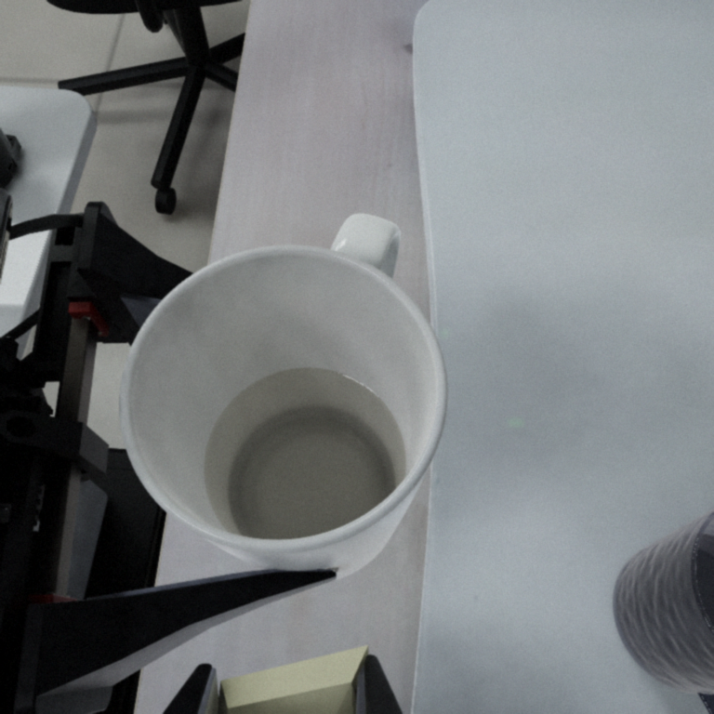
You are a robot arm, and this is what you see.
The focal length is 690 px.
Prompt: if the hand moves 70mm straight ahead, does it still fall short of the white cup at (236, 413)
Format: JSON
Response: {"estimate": true}

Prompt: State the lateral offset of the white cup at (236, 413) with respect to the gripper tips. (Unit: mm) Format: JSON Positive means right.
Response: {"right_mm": -33}

